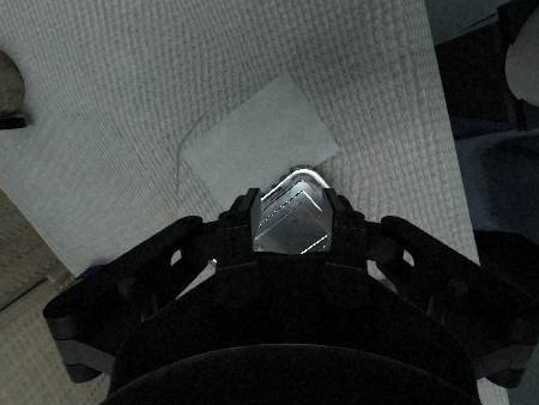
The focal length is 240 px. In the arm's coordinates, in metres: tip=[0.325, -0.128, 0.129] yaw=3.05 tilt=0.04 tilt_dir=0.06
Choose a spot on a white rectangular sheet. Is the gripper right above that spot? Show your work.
White rectangular sheet: at (276, 135)
Going straight down, the gripper lands at: (297, 142)
Gap right in the image ≈ -0.033 m
Gap up in the image ≈ 0.010 m
Image right, in the arm's axes = (cos(yaw), sin(yaw)) = (cos(3.05), sin(3.05)) = (-0.996, 0.091)
Image up, in the arm's axes = (-sin(yaw), cos(yaw)) = (-0.091, -0.996)
Move = gap right · image right + gap up · image up = -0.033 · (-0.996, 0.091) + 0.010 · (-0.091, -0.996) = (0.032, -0.013) m
Target = tip + move = (0.325, -0.128) + (0.032, -0.013) = (0.357, -0.141) m
Distance to move = √(0.032² + (-0.013)²) = 0.035 m
Lined up (within 0.02 m)? 0.035 ≥ 0.02, so no
